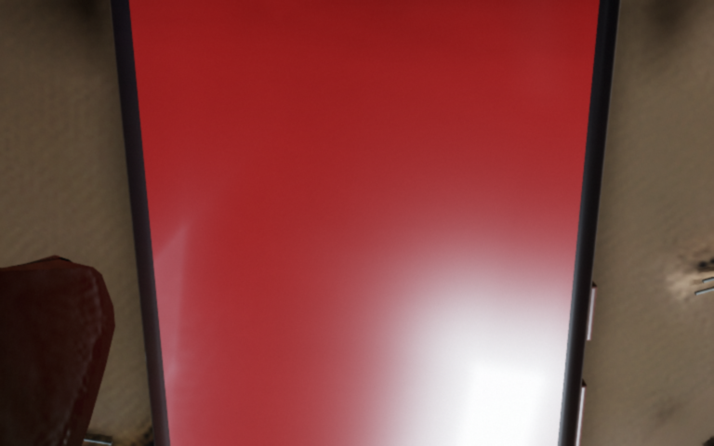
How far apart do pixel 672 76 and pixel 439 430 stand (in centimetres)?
7.5

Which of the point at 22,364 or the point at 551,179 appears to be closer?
the point at 22,364

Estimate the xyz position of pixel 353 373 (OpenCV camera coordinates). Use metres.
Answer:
(-0.001, 0.027, 0.129)

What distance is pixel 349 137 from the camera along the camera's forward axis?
0.116 m

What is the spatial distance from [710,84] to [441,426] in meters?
0.077

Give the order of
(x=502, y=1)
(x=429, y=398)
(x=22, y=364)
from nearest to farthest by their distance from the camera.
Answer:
(x=22, y=364) < (x=502, y=1) < (x=429, y=398)

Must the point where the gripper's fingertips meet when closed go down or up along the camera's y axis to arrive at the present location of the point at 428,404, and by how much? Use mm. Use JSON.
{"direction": "down", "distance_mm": 29}

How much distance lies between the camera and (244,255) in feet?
0.402

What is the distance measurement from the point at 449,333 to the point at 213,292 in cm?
4.2

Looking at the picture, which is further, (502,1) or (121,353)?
(121,353)

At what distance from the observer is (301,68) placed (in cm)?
11.3

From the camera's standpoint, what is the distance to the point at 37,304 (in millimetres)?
72

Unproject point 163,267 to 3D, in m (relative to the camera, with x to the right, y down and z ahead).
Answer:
(-0.034, 0.008, 0.124)

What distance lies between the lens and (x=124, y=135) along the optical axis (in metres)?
0.119

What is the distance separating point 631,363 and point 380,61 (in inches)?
3.08

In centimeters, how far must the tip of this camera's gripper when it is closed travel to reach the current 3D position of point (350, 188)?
3.6

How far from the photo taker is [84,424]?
83mm

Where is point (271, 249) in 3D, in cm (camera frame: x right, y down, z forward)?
(-1.5, 0.5, 12.2)

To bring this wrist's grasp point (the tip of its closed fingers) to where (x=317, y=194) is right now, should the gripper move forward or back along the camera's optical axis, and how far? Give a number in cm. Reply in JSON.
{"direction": "forward", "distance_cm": 3.4}

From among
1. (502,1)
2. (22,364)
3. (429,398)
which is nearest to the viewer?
(22,364)

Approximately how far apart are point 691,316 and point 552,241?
0.038 metres

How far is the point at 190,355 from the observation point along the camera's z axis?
129 millimetres

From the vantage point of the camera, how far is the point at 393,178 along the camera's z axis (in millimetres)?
118

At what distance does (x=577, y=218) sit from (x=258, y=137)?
54 mm

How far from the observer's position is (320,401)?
13.1 centimetres

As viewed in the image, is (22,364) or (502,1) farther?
(502,1)

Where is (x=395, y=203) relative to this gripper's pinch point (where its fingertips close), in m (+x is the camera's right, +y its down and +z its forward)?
(-0.004, -0.007, 0.034)
